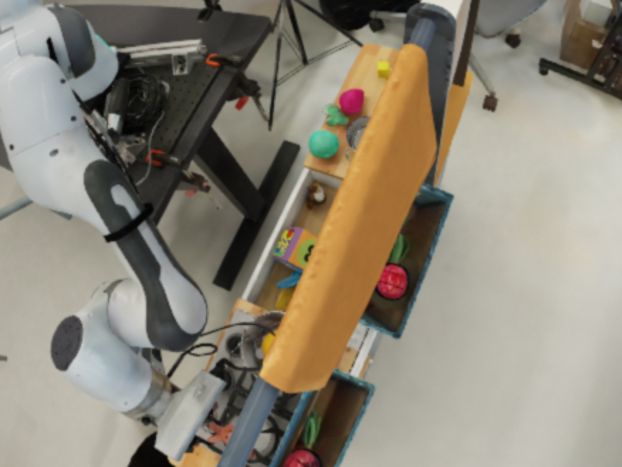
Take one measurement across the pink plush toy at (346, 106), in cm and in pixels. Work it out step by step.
Physical span ~ 11.0 cm
Edge pixels: (325, 122), (363, 94)
Span in pixels = sqrt((363 - 325)**2 + (122 - 94)**2) = 47 px
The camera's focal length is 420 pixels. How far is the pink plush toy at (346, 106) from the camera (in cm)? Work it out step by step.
Distance from the camera = focal length * physical span / span in pixels = 420 * 11.0 / 47 = 98.3 cm
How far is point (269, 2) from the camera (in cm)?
190.4
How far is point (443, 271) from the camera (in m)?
1.38
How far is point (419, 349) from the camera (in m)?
1.32
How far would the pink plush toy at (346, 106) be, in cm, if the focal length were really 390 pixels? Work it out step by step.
Distance from the camera = focal length * physical span / span in pixels = 390 * 11.0 / 47 = 91.3 cm
